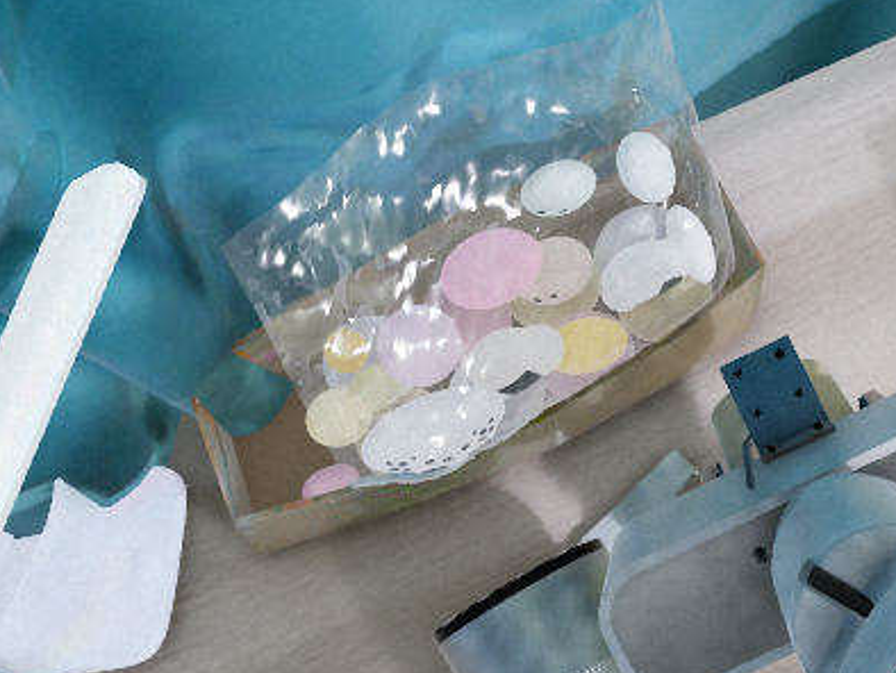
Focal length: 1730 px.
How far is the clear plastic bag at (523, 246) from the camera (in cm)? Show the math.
Actual span ≈ 20.8 cm
Edges: (270, 338), (715, 178)
Apparent span = sqrt((715 - 270)^2 + (338 - 178)^2) = 473 px
Depth = focal length * actual span / apparent span = 1730 * 20.8 / 473 = 76.1 cm
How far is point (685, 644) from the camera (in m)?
0.55
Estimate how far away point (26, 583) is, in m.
0.75
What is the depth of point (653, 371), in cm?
80.2
